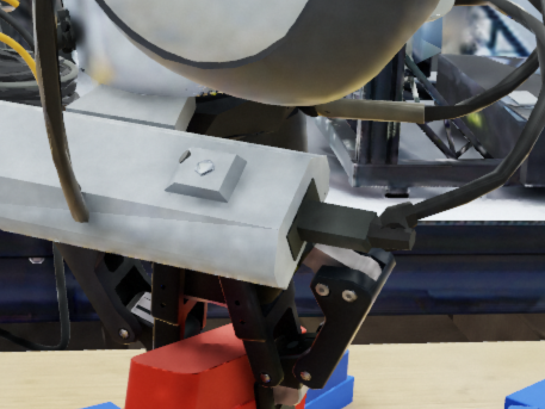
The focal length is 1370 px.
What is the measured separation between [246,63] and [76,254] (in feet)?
0.827

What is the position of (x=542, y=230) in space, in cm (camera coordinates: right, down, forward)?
(23.5, 2.3, 119.4)

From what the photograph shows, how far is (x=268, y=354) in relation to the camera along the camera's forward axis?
20.75 inches

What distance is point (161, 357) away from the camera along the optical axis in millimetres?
511

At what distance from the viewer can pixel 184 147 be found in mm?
406

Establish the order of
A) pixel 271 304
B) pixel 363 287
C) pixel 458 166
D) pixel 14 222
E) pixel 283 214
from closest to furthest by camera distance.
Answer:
pixel 283 214 → pixel 14 222 → pixel 363 287 → pixel 271 304 → pixel 458 166

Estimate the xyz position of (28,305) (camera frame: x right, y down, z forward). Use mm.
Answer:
(-204, 85, 1148)

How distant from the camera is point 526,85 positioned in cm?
141.6

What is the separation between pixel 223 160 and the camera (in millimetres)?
394

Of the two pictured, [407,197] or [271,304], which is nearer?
[271,304]

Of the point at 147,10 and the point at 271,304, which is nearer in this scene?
the point at 147,10

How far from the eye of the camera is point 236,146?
1.320 feet

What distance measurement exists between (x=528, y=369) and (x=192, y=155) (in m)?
0.683

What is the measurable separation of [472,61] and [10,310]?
0.638m

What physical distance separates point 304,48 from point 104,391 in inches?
26.73

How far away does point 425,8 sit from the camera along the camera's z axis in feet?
1.007

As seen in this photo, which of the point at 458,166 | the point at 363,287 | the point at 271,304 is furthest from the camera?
the point at 458,166

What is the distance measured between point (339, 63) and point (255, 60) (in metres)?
0.019

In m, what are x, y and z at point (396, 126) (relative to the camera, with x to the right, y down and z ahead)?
(0.111, -0.069, 1.228)

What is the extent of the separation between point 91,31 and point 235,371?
0.153m

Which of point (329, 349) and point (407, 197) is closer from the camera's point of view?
point (329, 349)

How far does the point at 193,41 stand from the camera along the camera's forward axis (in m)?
0.304

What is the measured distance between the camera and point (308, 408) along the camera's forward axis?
35.27 inches
